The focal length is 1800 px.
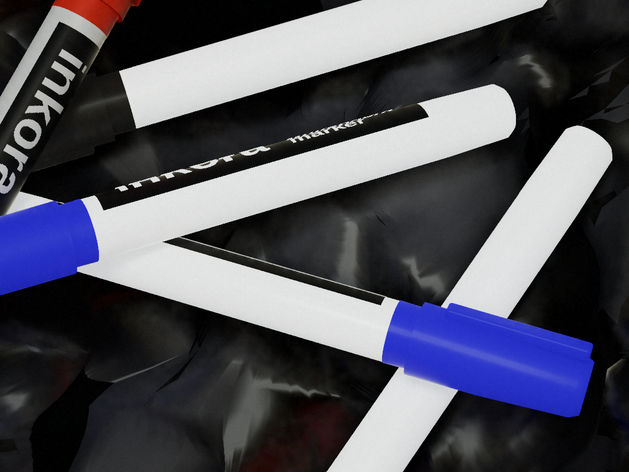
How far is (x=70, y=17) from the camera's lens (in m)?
0.374

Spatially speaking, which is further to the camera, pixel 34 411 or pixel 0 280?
pixel 34 411

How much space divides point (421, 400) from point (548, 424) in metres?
0.033

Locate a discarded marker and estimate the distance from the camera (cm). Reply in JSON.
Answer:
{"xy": [453, 130], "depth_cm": 38.4}

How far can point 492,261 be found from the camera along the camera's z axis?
0.380 meters

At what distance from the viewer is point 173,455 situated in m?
0.390

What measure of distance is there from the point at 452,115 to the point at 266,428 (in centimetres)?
7.8

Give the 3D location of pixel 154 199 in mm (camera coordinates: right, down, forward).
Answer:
(-32, -7, 365)

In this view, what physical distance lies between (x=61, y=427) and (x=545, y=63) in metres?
0.137

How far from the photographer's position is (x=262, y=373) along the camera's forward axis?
1.275 feet

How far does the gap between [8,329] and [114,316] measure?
0.077ft

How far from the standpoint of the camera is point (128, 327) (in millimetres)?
396

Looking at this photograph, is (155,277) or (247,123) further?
(247,123)

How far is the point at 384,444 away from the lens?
36.8cm

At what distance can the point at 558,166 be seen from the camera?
38.6 centimetres

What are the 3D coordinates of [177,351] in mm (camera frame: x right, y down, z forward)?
(-30, 25, 398)

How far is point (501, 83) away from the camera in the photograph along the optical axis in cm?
41.2

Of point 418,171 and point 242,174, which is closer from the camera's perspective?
point 242,174
